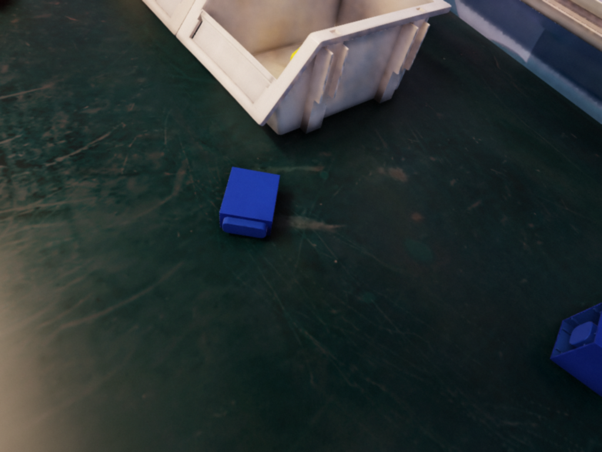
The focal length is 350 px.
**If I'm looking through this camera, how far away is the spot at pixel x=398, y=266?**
22.4 cm

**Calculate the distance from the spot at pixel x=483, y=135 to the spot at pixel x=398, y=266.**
17.9 cm

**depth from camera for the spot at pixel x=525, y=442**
17.6 cm

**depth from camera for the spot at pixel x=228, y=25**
29.0 cm

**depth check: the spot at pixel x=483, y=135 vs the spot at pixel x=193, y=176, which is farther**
the spot at pixel x=483, y=135

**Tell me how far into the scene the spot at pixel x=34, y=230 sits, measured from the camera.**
19.8 cm

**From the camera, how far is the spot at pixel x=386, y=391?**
17.9 cm

